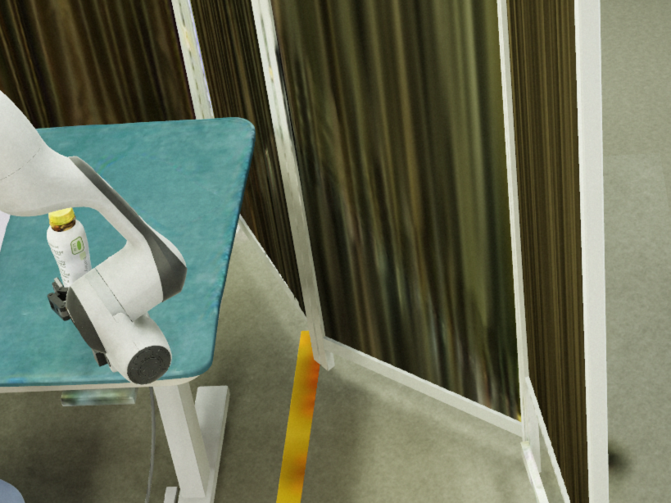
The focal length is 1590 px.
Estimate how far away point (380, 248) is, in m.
3.152
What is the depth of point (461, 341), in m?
3.157
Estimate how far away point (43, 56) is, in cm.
362.0
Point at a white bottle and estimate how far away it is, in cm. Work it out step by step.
Pixel: (74, 263)
Endpoints: (54, 256), (88, 244)
Apparent size = √((88 - 54)² + (256 - 244)²) = 36 px
Physical size ≈ 6.0 cm
Distance = focal length · physical size / apparent size = 1590 · 6.0 / 36 = 265.0 cm
